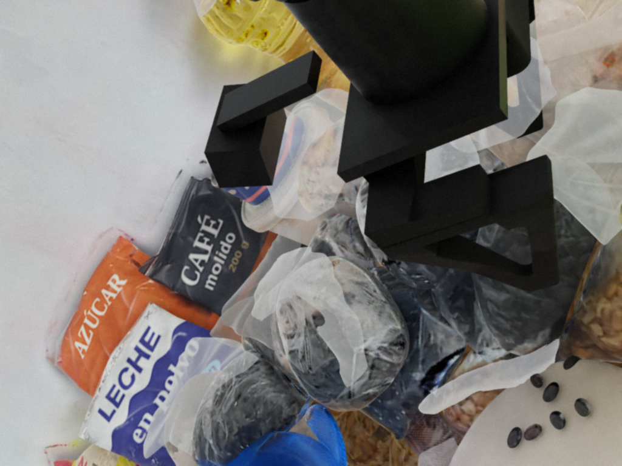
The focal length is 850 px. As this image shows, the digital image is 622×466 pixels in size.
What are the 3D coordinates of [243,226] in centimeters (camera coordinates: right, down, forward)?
(-5.9, -0.6, 75.1)

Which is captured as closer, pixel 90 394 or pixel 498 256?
pixel 498 256

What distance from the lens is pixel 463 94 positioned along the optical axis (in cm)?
29.0

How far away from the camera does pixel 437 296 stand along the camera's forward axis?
44.9 cm

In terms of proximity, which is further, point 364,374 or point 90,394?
point 90,394

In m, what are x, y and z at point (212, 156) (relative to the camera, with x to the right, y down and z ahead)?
(-0.041, -0.032, 0.354)

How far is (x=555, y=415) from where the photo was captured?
38.7cm

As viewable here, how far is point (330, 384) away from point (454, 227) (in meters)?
0.169

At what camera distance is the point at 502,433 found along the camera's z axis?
16.47 inches

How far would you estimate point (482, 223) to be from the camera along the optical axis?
0.293m

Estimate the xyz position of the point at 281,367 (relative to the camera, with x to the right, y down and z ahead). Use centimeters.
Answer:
(-1.7, 7.9, 49.8)

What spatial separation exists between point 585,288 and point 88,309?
521 millimetres

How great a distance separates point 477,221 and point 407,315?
172mm

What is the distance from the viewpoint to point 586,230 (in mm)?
374

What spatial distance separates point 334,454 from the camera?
1.401 feet

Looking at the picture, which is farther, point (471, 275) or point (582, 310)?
point (471, 275)

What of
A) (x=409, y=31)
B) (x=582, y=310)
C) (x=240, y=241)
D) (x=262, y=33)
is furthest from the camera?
(x=240, y=241)

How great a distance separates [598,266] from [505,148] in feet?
0.467

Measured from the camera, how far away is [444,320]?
45.5 centimetres

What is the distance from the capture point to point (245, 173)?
1.180 ft

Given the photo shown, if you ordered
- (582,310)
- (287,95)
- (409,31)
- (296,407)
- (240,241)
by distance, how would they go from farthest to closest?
(240,241) > (296,407) > (582,310) > (287,95) > (409,31)

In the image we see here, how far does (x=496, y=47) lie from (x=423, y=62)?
0.026 meters

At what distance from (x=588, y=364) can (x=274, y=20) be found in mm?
380
